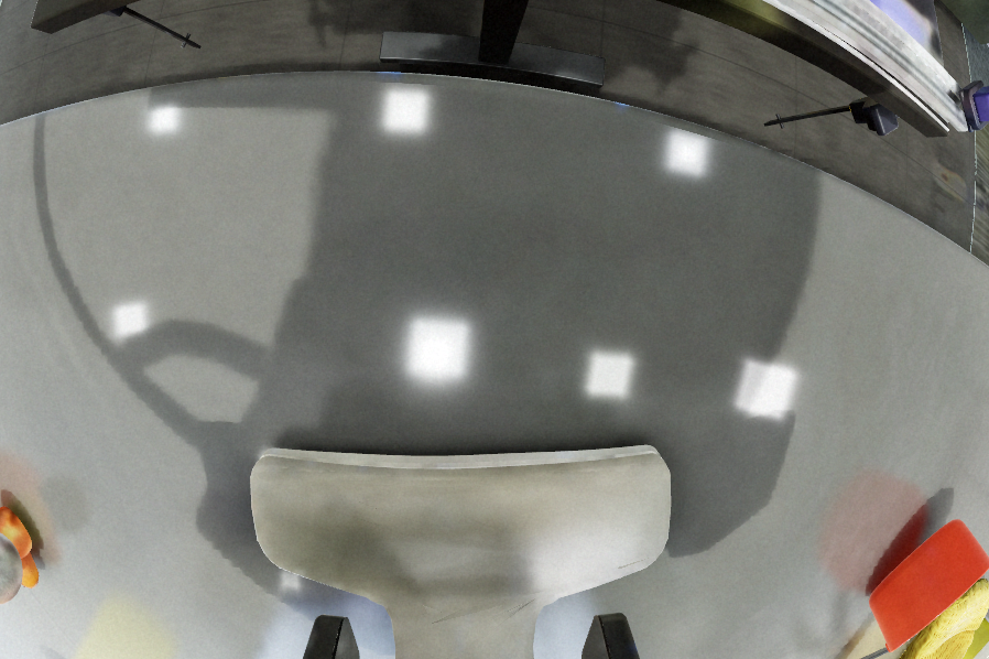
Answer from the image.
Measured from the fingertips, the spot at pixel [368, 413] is 5.7 cm away.
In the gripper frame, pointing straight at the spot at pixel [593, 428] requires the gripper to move up.
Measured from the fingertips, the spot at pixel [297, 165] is 10.7 cm away.
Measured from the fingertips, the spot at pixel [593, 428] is 5.5 cm away.
